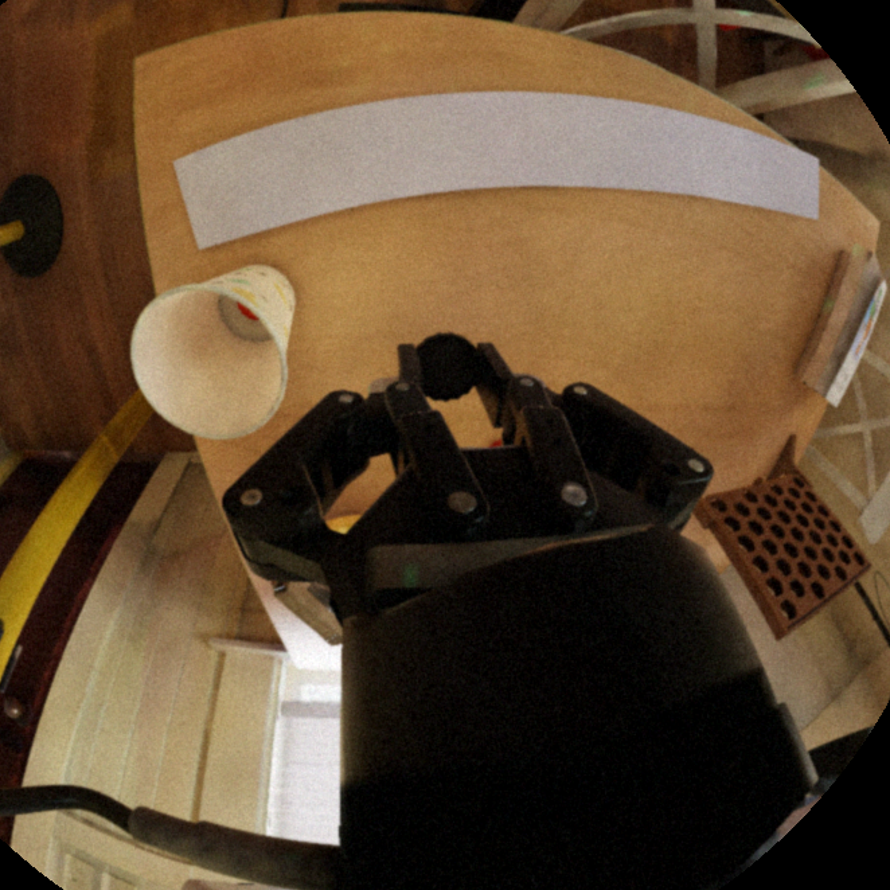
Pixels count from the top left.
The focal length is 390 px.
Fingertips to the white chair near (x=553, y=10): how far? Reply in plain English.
I estimate 40 cm.
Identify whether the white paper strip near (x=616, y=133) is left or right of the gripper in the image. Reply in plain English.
It's right for the white paper strip near (x=616, y=133).
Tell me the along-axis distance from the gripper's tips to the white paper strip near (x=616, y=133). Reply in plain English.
About 12 cm.
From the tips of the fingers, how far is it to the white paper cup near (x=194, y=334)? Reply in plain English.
The gap is 17 cm.
